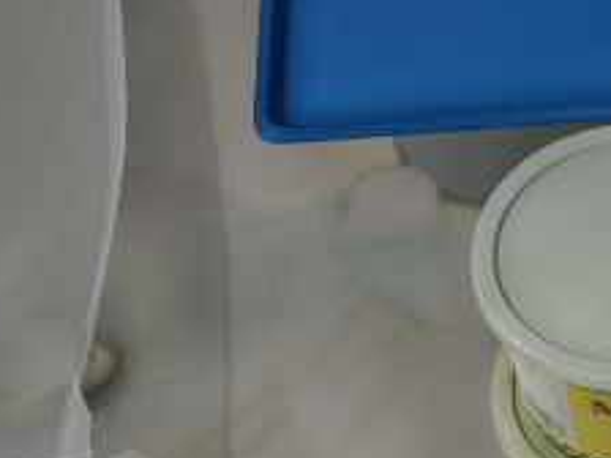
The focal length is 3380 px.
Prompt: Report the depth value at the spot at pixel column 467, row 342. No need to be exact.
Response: 1.9 m

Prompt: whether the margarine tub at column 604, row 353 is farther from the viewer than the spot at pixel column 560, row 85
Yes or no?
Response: No

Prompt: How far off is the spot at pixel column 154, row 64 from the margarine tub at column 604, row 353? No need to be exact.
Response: 0.6 m

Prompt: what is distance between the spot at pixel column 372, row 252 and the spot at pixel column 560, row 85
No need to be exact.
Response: 0.2 m

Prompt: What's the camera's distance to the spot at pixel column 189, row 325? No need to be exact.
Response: 1.9 m

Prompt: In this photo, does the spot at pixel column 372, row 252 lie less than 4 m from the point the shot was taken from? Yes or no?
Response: Yes

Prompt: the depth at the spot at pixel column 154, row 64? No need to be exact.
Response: 2.0 m

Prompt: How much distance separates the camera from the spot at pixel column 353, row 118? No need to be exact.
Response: 1.7 m

